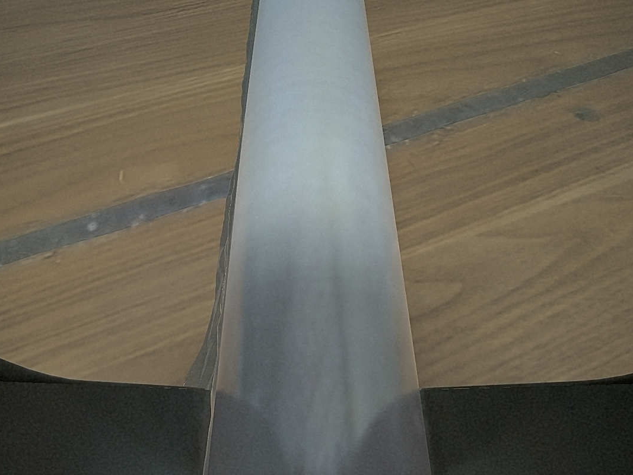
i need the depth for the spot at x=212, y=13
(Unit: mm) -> 337 mm
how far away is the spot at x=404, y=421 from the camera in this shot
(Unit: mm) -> 83 mm
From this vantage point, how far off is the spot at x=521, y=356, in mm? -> 197 mm
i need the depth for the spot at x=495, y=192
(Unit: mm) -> 248 mm
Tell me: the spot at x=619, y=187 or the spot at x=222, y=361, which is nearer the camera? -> The spot at x=222, y=361
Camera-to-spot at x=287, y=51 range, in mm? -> 135 mm
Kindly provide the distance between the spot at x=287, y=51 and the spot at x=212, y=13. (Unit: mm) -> 244 mm
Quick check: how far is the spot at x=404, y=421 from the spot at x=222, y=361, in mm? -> 39 mm
